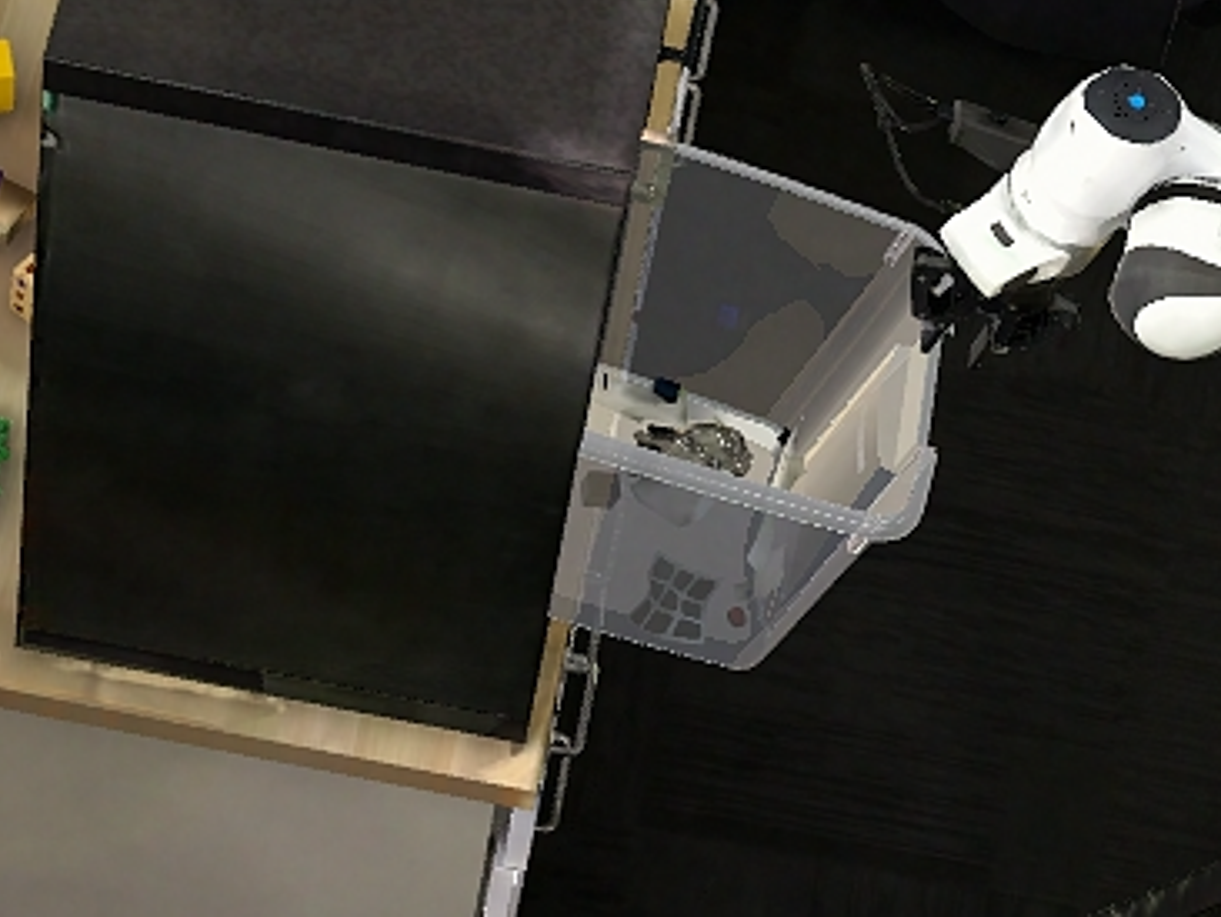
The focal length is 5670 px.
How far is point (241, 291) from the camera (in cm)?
397.8
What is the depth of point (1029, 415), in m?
5.737
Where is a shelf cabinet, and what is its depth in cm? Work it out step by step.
Position in the image: (442, 165)
Edges: (40, 120), (623, 231)
Size in pixels = sqrt((623 - 40)^2 + (231 - 120)^2) = 593 px
Actual size ≈ 40.1 cm
Distance = focal length * actual size / size in pixels = 5670 * 40.1 / 593 = 383.4 cm
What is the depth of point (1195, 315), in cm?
406.5
